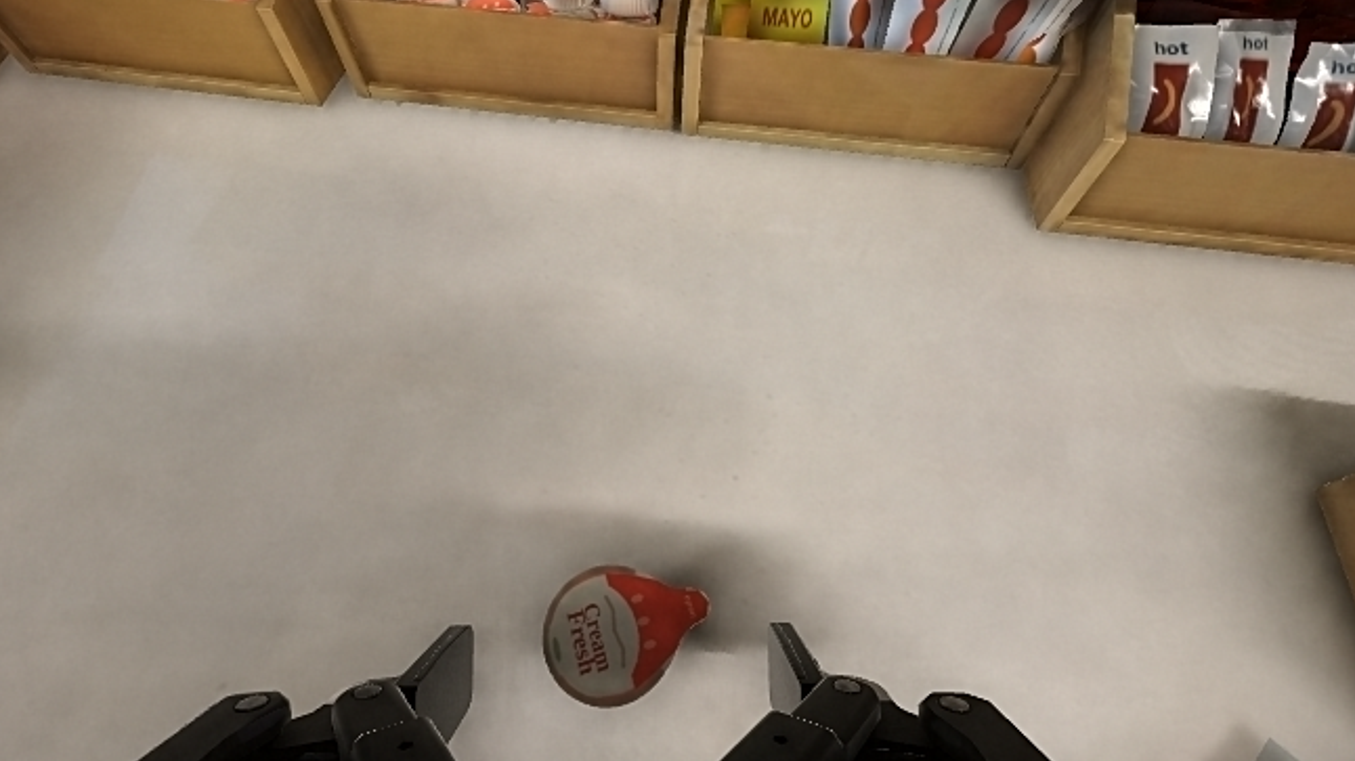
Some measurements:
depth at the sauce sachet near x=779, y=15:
26.8 cm
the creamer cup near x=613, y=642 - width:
3.5 cm
